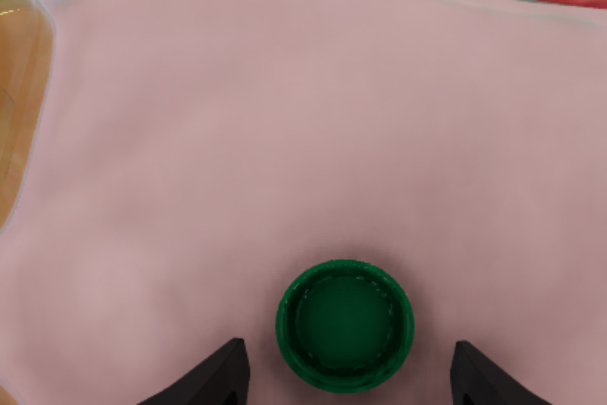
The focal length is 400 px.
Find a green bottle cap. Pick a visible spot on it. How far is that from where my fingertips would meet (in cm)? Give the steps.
Where the fingertips would meet: pixel (349, 358), depth ~ 10.5 cm
Green bottle cap: pixel (330, 324), depth ~ 11.9 cm
Forward = object depth - fingertip depth = 11.9 - 10.5 = 1.4 cm
Right of the fingertips ~ -0.6 cm
Down from the fingertips ~ -0.6 cm
Straight-line distance = sqrt(forward**2 + right**2 + down**2) = sqrt(1.4**2 + (-0.6)**2 + (-0.6)**2) = 1.6 cm
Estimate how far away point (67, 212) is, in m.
0.120
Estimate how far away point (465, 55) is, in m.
0.135
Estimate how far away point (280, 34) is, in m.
0.131
